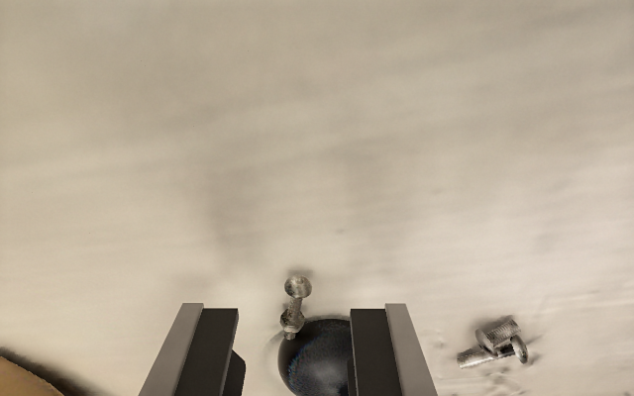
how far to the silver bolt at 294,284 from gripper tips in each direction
It's 0.1 cm to the left, 0.1 cm up and 1.8 cm forward.
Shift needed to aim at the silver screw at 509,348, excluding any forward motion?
Move the gripper 6.2 cm to the right and 2.5 cm down.
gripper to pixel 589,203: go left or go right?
For pixel 589,203, it's right.
